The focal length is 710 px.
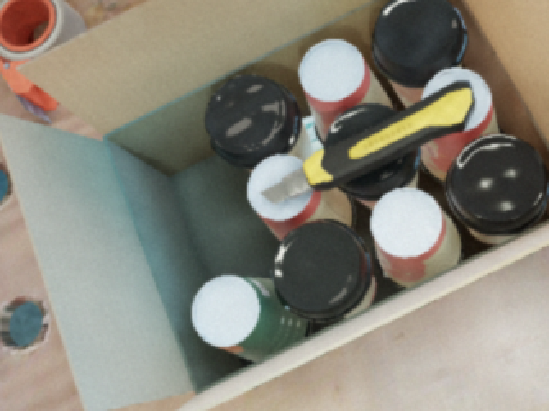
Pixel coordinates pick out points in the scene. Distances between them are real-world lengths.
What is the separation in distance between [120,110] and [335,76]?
0.617ft

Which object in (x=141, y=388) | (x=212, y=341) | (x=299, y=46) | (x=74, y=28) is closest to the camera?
(x=141, y=388)

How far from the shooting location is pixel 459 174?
551 mm

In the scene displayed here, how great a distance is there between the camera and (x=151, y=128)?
0.671 m

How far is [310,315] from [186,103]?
0.744 feet

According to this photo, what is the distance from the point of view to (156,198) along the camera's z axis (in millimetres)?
709

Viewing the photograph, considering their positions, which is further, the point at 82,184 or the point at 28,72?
the point at 82,184

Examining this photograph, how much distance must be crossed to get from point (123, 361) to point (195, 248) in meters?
0.233

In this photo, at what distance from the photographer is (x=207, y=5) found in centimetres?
55.4

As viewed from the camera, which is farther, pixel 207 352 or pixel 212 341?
pixel 207 352

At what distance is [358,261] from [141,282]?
0.178 meters

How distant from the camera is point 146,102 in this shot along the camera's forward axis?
63.5cm

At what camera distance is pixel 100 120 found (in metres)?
0.636

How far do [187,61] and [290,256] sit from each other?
18.5cm

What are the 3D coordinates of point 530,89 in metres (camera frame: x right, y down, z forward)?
(0.206, -0.094, 0.554)

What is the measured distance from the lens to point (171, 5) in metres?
0.541

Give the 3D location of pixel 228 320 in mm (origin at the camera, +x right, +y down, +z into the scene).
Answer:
(-36, 91, 580)

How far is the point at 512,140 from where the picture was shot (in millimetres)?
545

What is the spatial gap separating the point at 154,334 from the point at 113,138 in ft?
0.622

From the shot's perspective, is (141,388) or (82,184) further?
(82,184)

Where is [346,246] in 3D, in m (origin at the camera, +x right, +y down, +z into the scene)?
(0.057, 0.032, 0.562)

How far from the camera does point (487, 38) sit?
57.9cm

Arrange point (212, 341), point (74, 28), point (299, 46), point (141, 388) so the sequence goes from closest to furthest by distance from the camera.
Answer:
point (141, 388) < point (212, 341) < point (299, 46) < point (74, 28)
